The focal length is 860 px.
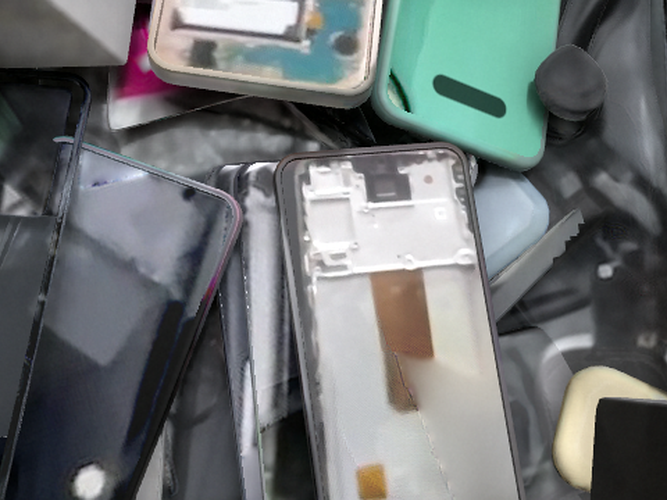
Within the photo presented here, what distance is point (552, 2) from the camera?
0.37 m

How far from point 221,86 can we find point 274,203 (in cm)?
5.0

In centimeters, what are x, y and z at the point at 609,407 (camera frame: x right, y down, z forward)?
(2.8, 1.6, 8.5)

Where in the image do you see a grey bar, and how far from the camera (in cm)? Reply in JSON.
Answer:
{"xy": [517, 275], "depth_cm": 35.7}

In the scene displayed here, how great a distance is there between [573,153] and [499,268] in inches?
2.36

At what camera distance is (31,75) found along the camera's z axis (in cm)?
32.5

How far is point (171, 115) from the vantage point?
0.33m

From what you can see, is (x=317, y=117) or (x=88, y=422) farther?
(x=317, y=117)

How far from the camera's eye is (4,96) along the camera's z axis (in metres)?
0.33

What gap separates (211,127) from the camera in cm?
33.2

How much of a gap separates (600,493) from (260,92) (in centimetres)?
23.1

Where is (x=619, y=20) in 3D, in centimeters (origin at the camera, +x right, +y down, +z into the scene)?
(12.8, -10.3, 38.2)

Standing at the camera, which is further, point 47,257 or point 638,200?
point 638,200

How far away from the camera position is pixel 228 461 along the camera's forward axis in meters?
0.32

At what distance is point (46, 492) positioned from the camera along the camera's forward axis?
0.998 feet

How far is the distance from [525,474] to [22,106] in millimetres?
237

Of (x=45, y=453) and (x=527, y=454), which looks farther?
(x=527, y=454)

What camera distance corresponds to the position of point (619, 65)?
0.38 meters
